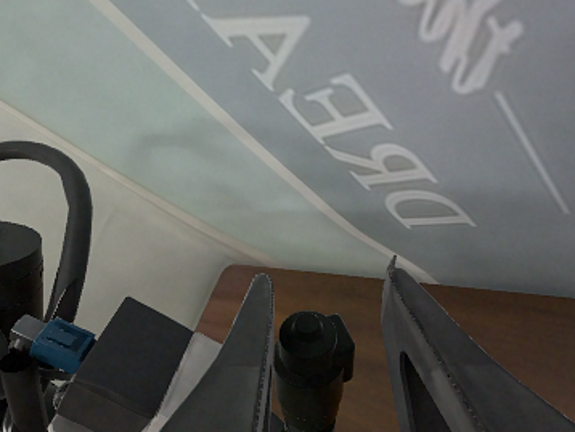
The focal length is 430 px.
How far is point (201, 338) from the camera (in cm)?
13.5
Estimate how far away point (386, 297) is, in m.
0.10
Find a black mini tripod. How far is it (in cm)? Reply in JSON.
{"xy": [305, 368], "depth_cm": 10.2}
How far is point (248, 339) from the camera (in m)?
0.08
